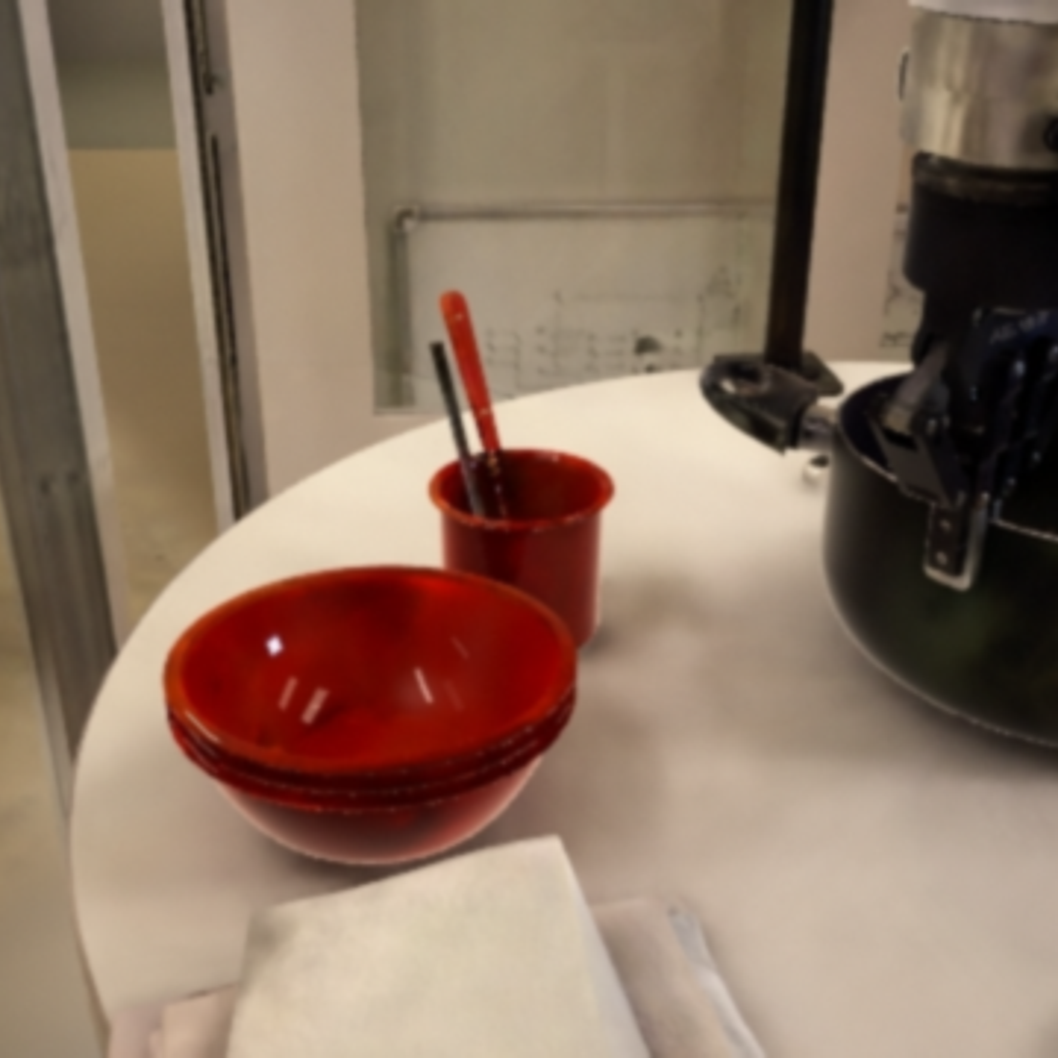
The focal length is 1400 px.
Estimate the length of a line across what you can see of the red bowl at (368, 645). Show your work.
Actual span ≈ 16.1 cm
Edge pixels: (165, 671), (576, 671)
Apparent span = 576 - 165 = 411 px
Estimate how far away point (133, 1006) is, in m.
0.49
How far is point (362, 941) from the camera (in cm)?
45.3
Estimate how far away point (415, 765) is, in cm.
49.1
